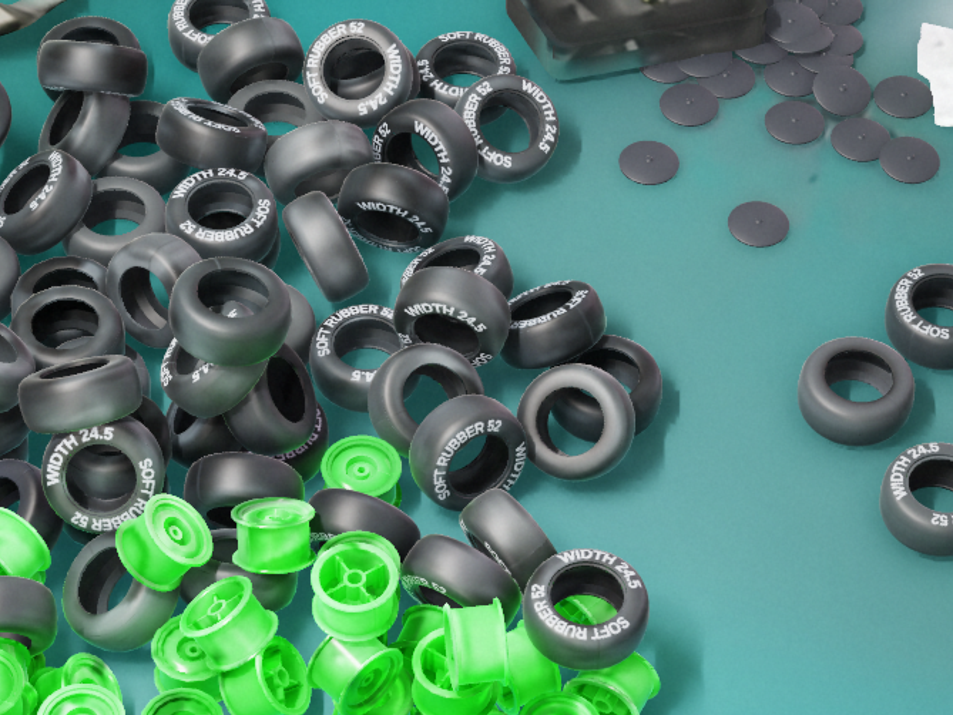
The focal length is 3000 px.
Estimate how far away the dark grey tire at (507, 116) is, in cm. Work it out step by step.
Actual size ≈ 5.0 cm
Edges: (494, 75), (527, 177)
Size in pixels = √((527 - 494)² + (177 - 75)²) = 107 px
Depth = focal length × actual size / size in pixels = 3000 × 5.0 / 107 = 140.2 cm
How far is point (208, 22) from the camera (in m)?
1.456
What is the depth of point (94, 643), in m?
1.209
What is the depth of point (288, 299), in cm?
122.6
